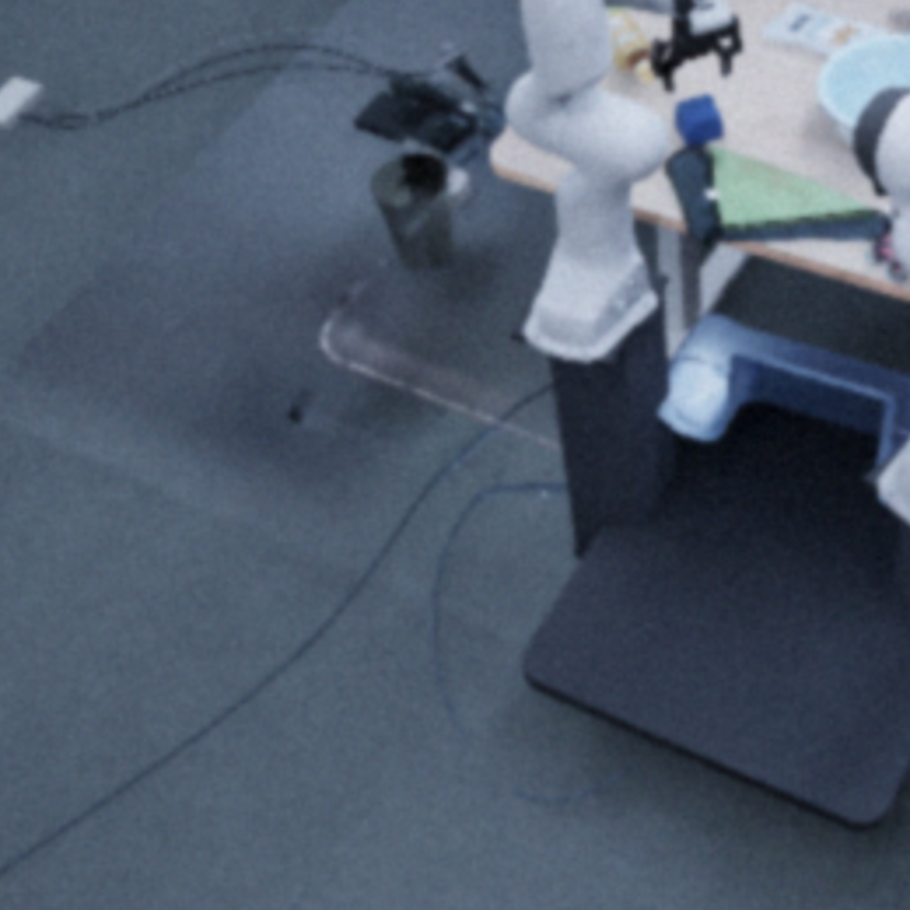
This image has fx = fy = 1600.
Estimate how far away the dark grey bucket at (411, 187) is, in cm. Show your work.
True span ≈ 25.6 cm
Edge pixels: (409, 154), (415, 268)
Apparent span = √((415 - 409)² + (268 - 154)²) = 114 px
Depth = focal length × true span / apparent span = 1600 × 25.6 / 114 = 359.3 cm
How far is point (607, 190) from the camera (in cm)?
227.8
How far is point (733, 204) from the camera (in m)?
2.578
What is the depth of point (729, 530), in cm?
278.1
